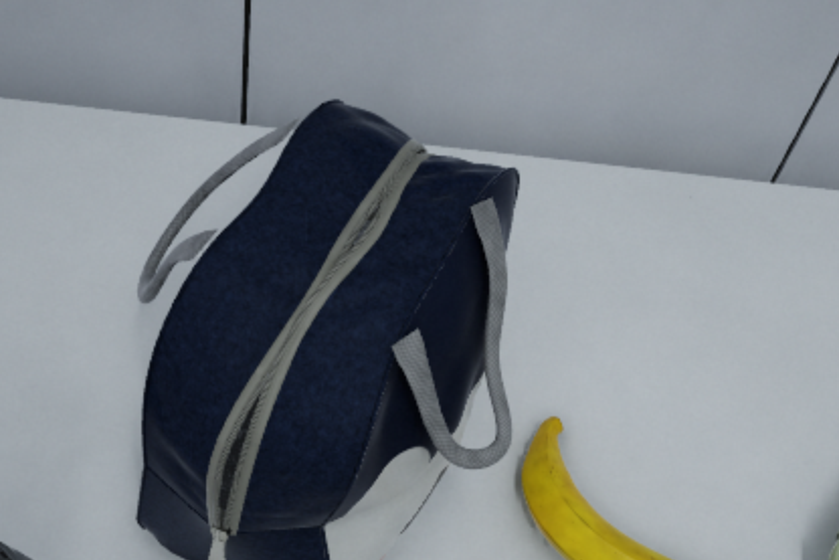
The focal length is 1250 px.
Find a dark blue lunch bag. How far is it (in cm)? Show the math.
Location: (354, 427)
Endpoints: (156, 342), (500, 372)
Size in pixels = √((500 − 156)² + (372 − 342)²) = 345 px
True size ≈ 17.5 cm
Depth = focal length × true size / size in pixels = 1250 × 17.5 / 345 = 63.4 cm
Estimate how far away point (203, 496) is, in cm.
62.5
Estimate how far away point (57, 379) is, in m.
0.779
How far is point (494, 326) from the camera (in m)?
0.646
